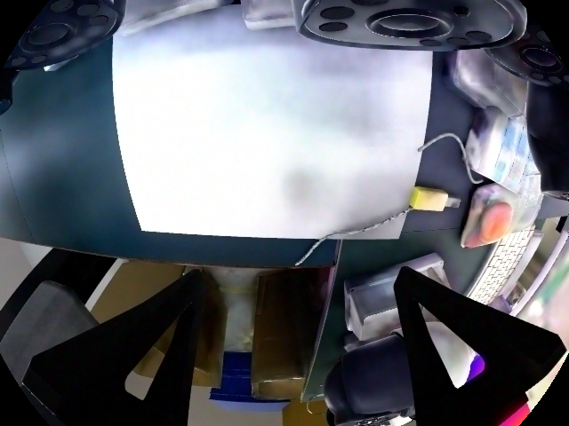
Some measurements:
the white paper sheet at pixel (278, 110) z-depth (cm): 16.5
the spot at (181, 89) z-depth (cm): 15.0
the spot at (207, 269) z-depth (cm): 118.6
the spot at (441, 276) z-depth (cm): 22.5
